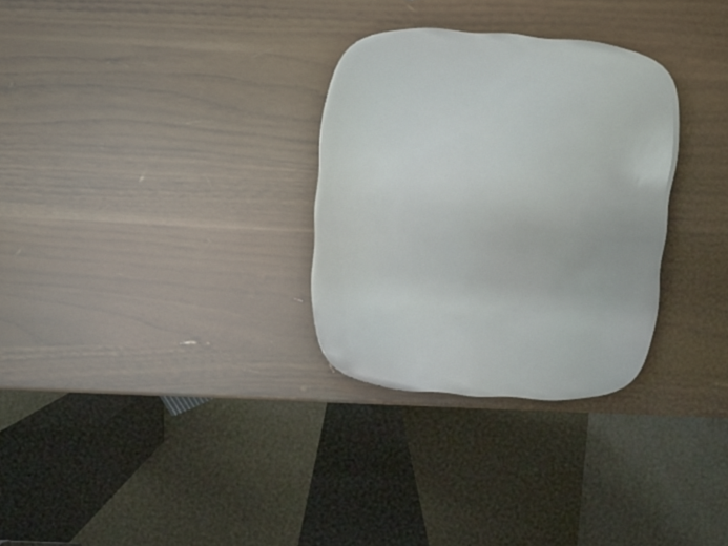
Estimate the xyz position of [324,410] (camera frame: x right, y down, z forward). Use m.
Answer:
(-0.087, 0.300, 1.260)

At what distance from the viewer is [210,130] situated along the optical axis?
0.36 metres

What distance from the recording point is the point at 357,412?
1057 millimetres

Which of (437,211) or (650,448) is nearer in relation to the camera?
(437,211)

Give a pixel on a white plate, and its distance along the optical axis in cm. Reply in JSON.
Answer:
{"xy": [531, 216], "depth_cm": 35.5}

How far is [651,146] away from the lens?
1.109 feet

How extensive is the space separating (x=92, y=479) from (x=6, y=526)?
226mm

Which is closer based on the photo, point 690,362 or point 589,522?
point 690,362

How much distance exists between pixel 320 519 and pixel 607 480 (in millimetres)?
742

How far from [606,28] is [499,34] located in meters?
0.07

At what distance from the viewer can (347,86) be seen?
1.092ft

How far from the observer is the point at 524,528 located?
50.47 inches

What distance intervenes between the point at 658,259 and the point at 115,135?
338 millimetres

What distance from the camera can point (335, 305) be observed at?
1.141 ft

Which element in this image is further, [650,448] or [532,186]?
[650,448]

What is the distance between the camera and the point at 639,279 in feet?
1.14

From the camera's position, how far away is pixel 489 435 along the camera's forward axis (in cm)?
126.5

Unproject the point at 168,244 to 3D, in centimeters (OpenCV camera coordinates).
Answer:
(-12.1, -1.8, 36.2)
